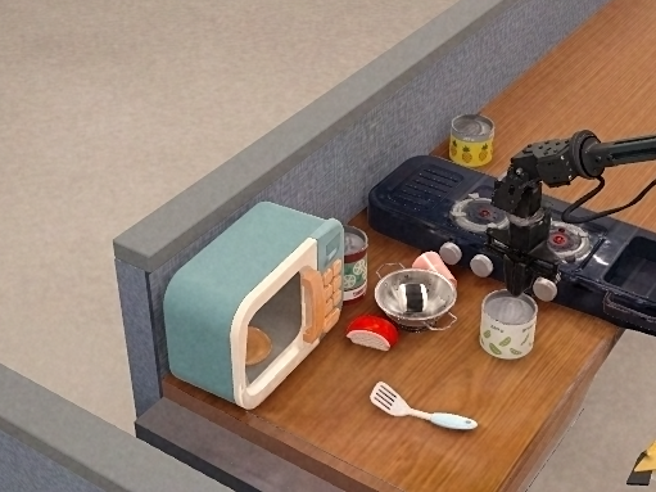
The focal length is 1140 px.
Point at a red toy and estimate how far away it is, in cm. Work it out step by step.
Pixel: (365, 330)
Edge pixels: (349, 326), (397, 338)
Size in the image = √((397 - 349)² + (338 - 326)²) = 49 px
Real size ≈ 5.9 cm
Distance = focal length · real size / size in the image = 1140 · 5.9 / 49 = 137.3 cm
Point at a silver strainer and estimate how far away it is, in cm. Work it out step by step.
Pixel: (416, 321)
Edge pixels: (374, 298), (456, 298)
Size in the image = 456 - 374 = 82 px
Real size ≈ 9.8 cm
Distance = focal length · real size / size in the image = 1140 · 9.8 / 82 = 136.2 cm
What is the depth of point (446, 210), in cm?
151.7
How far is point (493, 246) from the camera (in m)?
1.315
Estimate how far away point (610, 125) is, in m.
1.802
